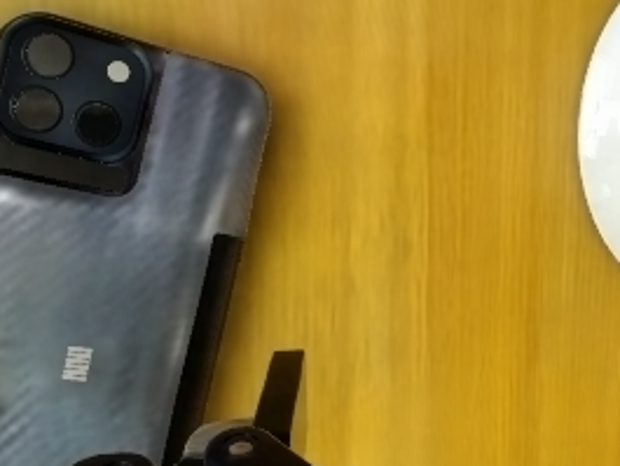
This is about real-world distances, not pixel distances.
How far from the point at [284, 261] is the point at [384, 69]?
I'd say 3 inches.

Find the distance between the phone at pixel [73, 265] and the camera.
About 8 inches.

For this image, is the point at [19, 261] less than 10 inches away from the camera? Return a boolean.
True

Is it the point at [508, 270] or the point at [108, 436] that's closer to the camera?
That would be the point at [108, 436].

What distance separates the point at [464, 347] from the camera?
10 inches, roughly.

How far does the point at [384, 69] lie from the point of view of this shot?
It's roughly 9 inches from the lens.

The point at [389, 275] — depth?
I'd estimate 9 inches.

